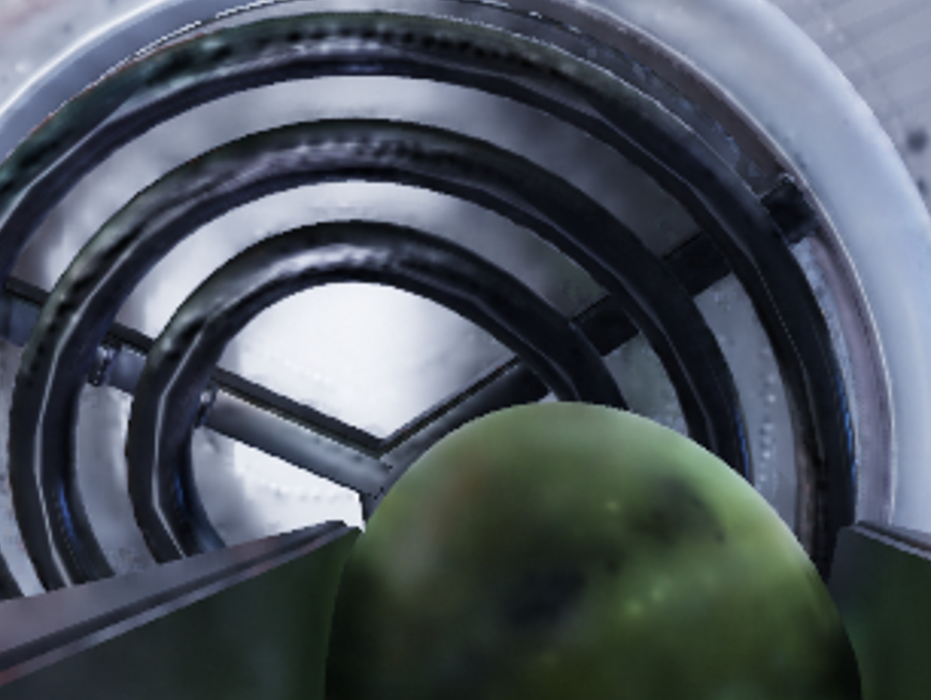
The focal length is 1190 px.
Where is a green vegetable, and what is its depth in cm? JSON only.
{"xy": [683, 686], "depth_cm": 6.9}
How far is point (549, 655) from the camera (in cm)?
6.8
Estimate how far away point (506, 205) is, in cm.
12.0
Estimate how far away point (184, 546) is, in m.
0.127
